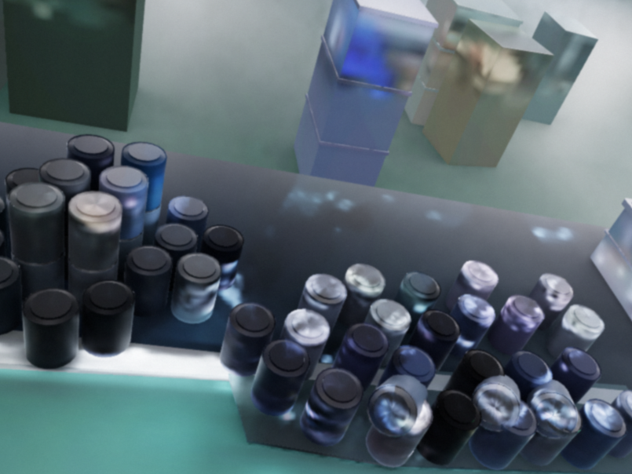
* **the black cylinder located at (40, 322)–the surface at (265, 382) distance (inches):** 10
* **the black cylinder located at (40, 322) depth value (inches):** 27
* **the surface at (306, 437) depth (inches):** 29
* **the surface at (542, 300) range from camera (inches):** 39
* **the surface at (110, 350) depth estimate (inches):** 30
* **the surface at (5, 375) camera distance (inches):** 29
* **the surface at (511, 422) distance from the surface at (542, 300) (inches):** 13
